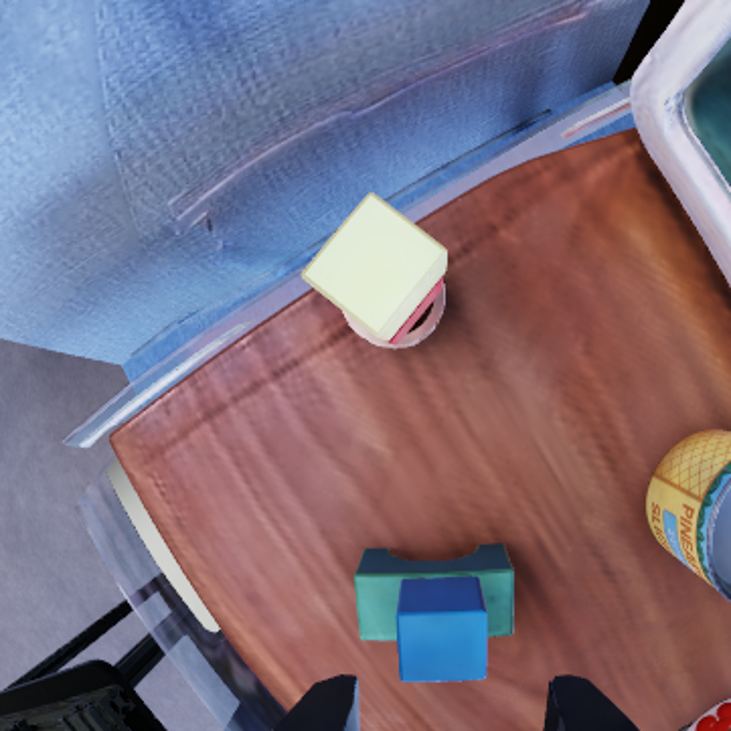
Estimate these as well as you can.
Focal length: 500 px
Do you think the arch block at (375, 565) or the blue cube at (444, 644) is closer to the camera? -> The blue cube
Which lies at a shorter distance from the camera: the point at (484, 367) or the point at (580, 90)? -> The point at (484, 367)
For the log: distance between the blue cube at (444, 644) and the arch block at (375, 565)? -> Approximately 0.049 m
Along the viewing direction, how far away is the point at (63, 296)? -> Approximately 0.355 m
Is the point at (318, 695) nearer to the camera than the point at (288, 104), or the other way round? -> The point at (318, 695)
